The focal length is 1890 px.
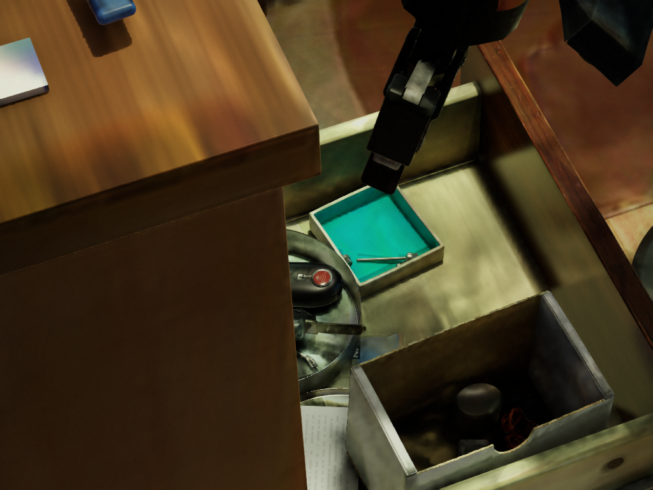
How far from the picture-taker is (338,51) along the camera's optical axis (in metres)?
2.748

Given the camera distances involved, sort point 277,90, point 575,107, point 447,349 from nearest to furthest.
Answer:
1. point 277,90
2. point 447,349
3. point 575,107

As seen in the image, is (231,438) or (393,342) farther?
(393,342)

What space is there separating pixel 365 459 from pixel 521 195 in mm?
233

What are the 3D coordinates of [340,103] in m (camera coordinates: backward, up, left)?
(-2.690, 0.201, -0.020)

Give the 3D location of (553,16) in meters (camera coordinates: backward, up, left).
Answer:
(-2.776, 0.334, -0.332)

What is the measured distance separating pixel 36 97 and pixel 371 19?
6.678ft

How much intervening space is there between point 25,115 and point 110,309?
0.094 meters

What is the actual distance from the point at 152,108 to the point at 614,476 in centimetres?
53.7

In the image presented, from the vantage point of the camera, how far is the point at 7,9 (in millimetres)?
804

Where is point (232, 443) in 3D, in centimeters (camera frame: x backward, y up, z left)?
(-93.1, -9.7, 4.6)

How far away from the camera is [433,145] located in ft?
4.442

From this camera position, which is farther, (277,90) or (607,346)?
(607,346)

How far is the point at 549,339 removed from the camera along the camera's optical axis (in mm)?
1220

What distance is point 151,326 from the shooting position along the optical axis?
829mm

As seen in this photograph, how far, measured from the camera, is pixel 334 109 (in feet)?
8.807

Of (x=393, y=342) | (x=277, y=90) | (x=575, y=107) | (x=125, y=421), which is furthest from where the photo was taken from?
(x=575, y=107)

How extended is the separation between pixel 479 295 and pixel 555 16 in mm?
1522

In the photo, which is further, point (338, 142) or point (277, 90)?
point (338, 142)

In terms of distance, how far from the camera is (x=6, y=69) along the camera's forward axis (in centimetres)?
77.9

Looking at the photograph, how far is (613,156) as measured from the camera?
2.621m

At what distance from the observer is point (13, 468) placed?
876 millimetres

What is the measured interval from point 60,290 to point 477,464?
1.429 feet
